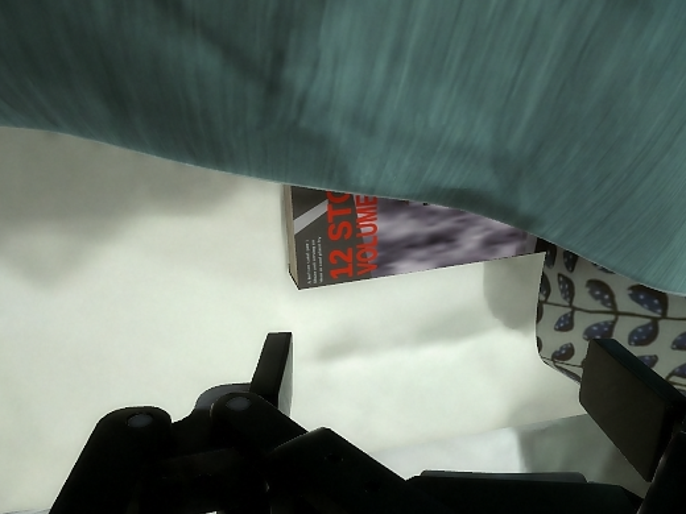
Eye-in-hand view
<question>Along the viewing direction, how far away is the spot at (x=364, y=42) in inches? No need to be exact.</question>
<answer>5 inches</answer>
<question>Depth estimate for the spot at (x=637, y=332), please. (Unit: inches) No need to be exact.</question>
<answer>10 inches</answer>
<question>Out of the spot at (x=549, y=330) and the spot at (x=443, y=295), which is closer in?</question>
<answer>The spot at (x=549, y=330)</answer>
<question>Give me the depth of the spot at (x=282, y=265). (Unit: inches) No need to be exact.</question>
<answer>12 inches</answer>
